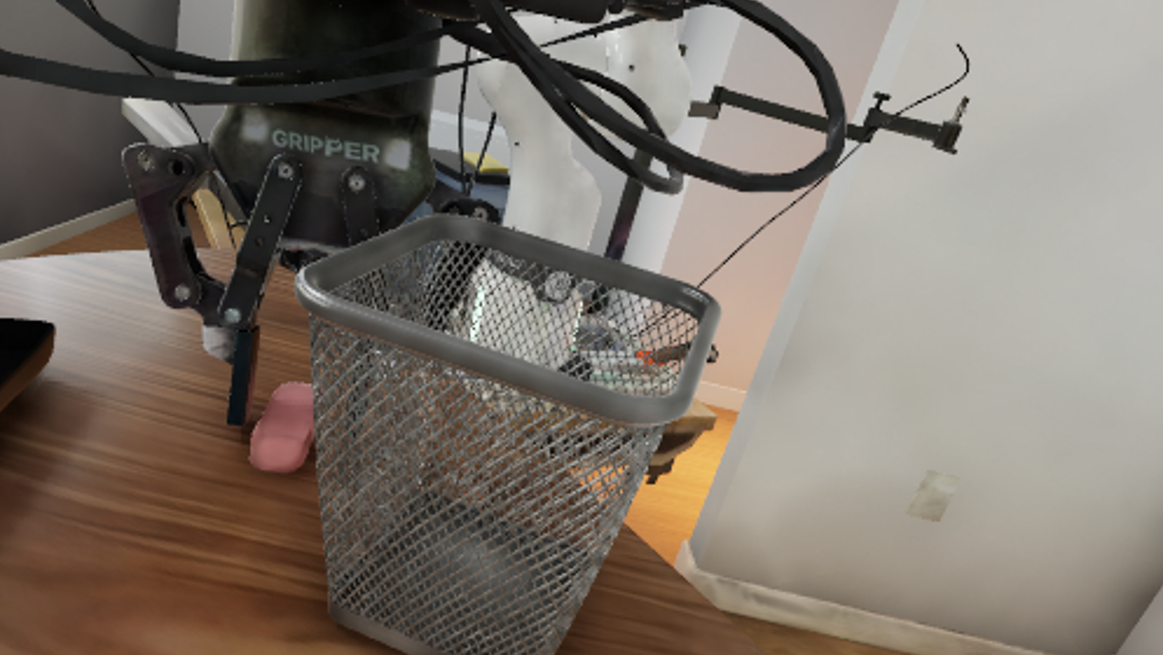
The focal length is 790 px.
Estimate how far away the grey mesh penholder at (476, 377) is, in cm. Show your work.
Real span ≈ 13.5 cm
Edge pixels: (363, 633), (539, 236)
Span in the image = √((539 − 363)² + (633 − 236)²) = 434 px
Distance = focal length × real span / span in the image = 790 × 13.5 / 434 = 24.6 cm
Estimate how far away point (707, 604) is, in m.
0.282
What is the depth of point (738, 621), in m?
1.980
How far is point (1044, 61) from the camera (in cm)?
150.1
